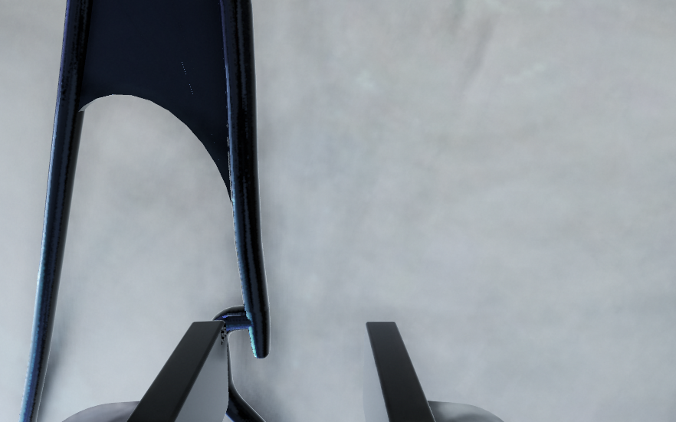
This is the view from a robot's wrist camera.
is the black hanger at (187, 50) behind the point at (297, 113) depth-wise

Nope

Say the depth of the point at (97, 34).

Roughly 9.8 cm

Is the point at (267, 318) more distant from the camera than 4.6 cm?

Yep

Are the camera and the point at (381, 19) separated by more than 8 cm?

Yep

Distance between the point at (631, 31) and the black hanger at (187, 50) please

Roughly 13.2 cm

Judge whether the point at (631, 31) lies more than 30 cm away from the camera.

Nope

